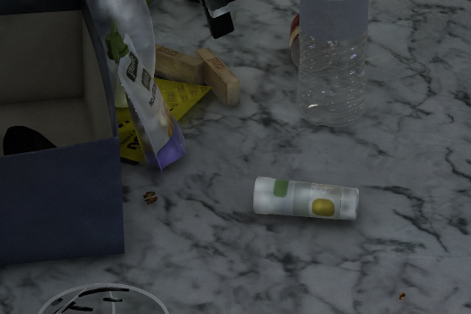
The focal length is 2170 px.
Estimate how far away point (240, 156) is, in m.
1.990
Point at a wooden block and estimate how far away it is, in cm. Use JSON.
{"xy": [229, 82], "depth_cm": 205.3}
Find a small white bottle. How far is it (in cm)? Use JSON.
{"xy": [329, 205], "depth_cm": 187.9}
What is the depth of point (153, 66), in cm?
204.3
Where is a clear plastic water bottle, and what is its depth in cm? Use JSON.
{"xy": [343, 91], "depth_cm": 200.8}
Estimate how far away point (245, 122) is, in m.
2.042
